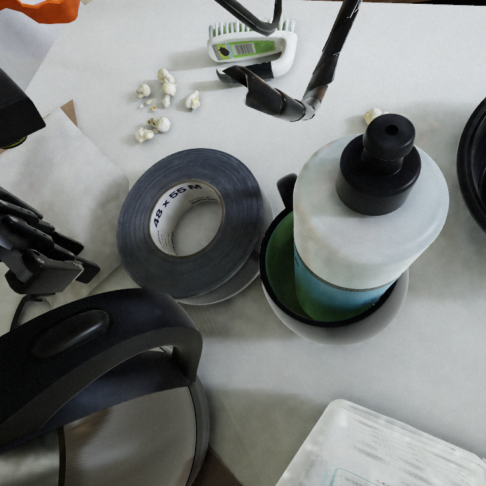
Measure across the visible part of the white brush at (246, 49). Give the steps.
Real size ≈ 10.5 cm
Edges: (208, 52), (296, 47)
Apparent size = √((296 − 208)² + (52 − 47)²) = 88 px
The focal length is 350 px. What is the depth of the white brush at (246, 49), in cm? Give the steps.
Depth = focal length × real size / apparent size = 350 × 10.5 / 88 = 41.8 cm
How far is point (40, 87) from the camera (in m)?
0.544
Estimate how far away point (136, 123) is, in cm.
45.6
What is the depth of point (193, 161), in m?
0.348
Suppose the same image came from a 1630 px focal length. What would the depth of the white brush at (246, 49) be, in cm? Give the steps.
Depth = focal length × real size / apparent size = 1630 × 10.5 / 88 = 194.5 cm
